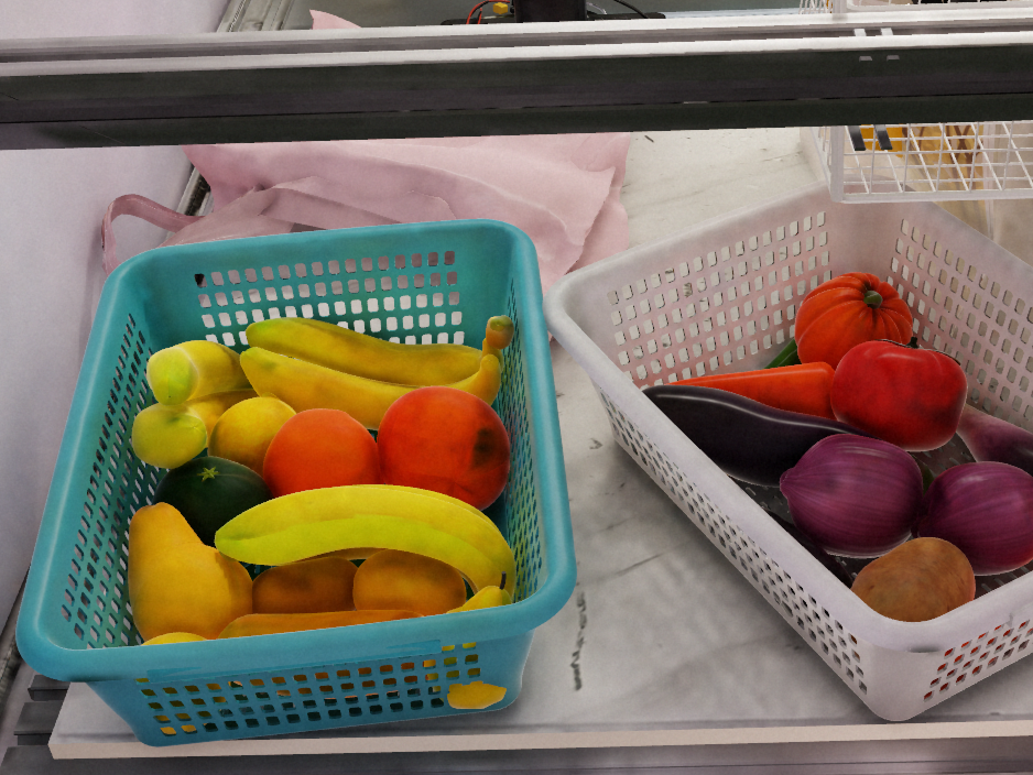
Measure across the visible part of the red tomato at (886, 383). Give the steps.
Actual span ≈ 7.6 cm
Edge pixels: (839, 362), (960, 416)
Span in pixels = sqrt((960 - 839)^2 + (416 - 362)^2) = 133 px
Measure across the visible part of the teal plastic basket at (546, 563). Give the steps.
Actual span ≈ 26.2 cm
Edge pixels: (44, 509), (563, 453)
Span in pixels = sqrt((563 - 44)^2 + (509 - 453)^2) = 522 px
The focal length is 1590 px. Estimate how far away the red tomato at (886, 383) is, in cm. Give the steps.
Depth = focal length * actual span / span in pixels = 1590 * 7.6 / 133 = 90.9 cm
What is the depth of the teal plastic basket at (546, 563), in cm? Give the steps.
Depth = focal length * actual span / span in pixels = 1590 * 26.2 / 522 = 79.8 cm
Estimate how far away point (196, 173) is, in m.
1.354
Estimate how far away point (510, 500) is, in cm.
89.9
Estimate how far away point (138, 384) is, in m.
0.935
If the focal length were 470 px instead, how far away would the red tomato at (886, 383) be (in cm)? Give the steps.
Depth = focal length * actual span / span in pixels = 470 * 7.6 / 133 = 26.9 cm
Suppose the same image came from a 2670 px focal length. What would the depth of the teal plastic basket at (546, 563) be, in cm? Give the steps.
Depth = focal length * actual span / span in pixels = 2670 * 26.2 / 522 = 134.0 cm
